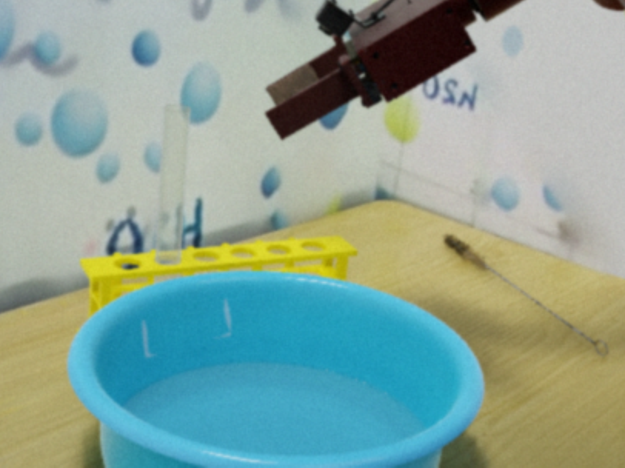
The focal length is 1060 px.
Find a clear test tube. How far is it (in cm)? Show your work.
Position in the image: (167, 216)
Endpoints: (167, 264), (177, 104)
Size in the image = √((177 - 167)² + (264 - 104)²) = 160 px
Real size ≈ 12.4 cm
Distance = focal length × real size / size in the image = 1060 × 12.4 / 160 = 82.2 cm
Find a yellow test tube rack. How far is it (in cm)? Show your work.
Position in the image: (105, 274)
Endpoints: (89, 287), (355, 249)
Size in the image = √((355 - 89)² + (287 - 249)²) = 269 px
Real size ≈ 21.8 cm
Distance = focal length × real size / size in the image = 1060 × 21.8 / 269 = 85.9 cm
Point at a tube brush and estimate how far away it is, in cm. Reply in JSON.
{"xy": [451, 245], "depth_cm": 114.5}
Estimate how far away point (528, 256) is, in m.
1.161
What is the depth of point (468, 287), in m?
1.058
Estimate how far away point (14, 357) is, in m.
0.821
